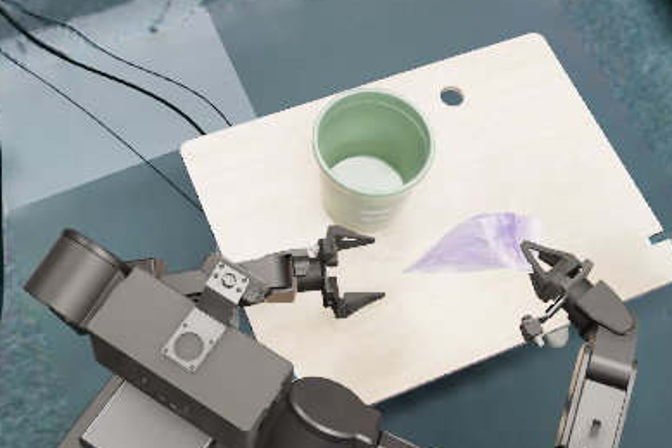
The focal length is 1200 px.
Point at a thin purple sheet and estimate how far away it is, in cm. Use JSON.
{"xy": [484, 241], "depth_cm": 198.3}
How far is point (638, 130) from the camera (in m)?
3.183
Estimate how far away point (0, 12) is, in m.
3.164
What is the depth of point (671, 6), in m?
3.436
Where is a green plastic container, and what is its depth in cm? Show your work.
Position in the image: (358, 170)
Edge pixels: (312, 131), (417, 184)
Size in the image = sqrt((417 - 312)**2 + (184 - 131)**2) = 118 px
Real size ~ 20.6 cm
Distance = focal length * real size / size in the image = 1200 * 20.6 / 118 = 209.5 cm
